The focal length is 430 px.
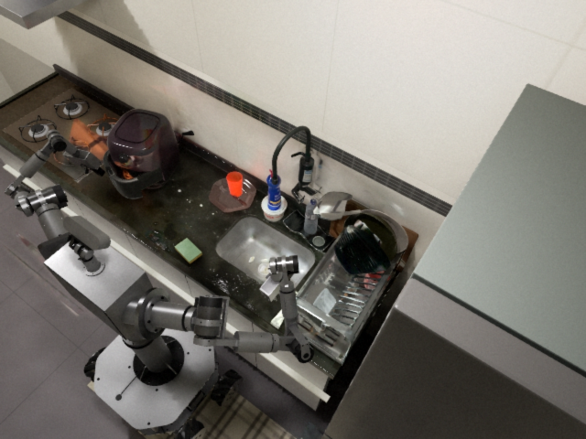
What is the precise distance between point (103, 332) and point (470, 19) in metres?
2.451

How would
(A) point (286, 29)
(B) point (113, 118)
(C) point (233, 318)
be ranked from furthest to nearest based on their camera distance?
(B) point (113, 118) > (C) point (233, 318) > (A) point (286, 29)

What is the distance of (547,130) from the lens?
956 millimetres

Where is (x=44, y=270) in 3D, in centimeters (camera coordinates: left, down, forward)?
(160.2, 32.8, 276.9)

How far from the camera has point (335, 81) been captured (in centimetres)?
143.5

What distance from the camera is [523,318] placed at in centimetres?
69.1

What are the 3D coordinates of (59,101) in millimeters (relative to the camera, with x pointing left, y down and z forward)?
(1349, -687, 2487)

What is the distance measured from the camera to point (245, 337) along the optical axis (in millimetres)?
1350

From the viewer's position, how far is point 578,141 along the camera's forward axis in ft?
3.081

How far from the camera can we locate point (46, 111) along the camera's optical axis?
2.434m

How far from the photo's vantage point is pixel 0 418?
2.258 meters

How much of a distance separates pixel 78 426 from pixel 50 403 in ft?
0.687

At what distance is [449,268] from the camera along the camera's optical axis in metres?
0.740

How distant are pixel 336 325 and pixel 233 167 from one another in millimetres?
1040

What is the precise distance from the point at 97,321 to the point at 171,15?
1816mm

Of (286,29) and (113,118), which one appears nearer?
(286,29)

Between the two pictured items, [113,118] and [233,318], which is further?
[113,118]
